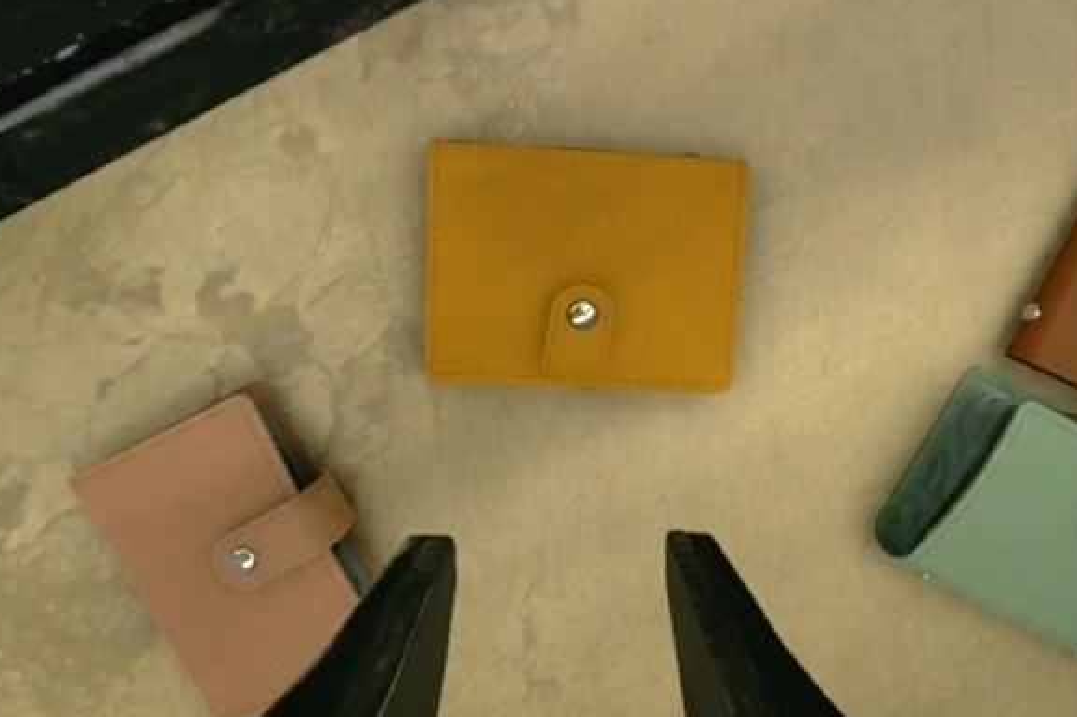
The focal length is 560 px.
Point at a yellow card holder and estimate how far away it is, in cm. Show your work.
Position in the image: (585, 309)
Edge pixels: (425, 258), (742, 277)
Size in pixels = sqrt((742 - 425)**2 + (277 - 258)**2) = 318 px
Physical size ~ 10.5 cm
Depth = focal length * physical size / size in pixels = 560 * 10.5 / 318 = 18.5 cm
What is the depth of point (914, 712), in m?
0.228
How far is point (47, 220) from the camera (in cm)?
20.6
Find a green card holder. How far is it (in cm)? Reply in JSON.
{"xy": [962, 502], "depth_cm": 18.6}
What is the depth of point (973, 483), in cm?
18.5
